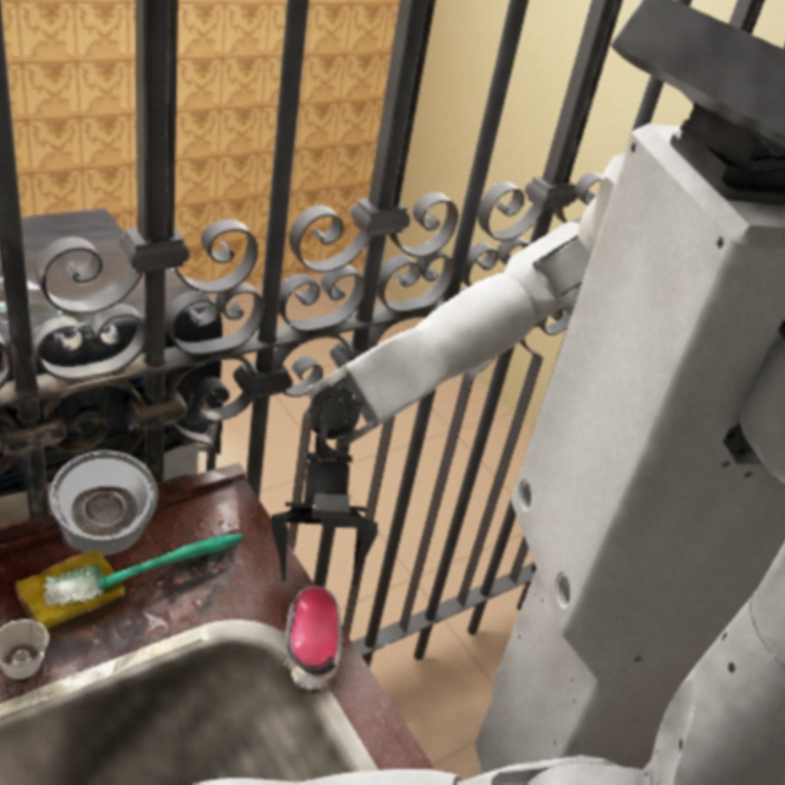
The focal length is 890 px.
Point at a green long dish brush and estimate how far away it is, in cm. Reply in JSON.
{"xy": [94, 586], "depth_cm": 108.2}
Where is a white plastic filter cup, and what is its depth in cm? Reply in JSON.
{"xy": [34, 635], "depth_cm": 103.6}
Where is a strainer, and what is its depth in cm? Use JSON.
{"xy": [104, 512], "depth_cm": 114.1}
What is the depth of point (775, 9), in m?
1.93
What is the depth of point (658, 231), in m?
0.66
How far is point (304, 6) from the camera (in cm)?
99.7
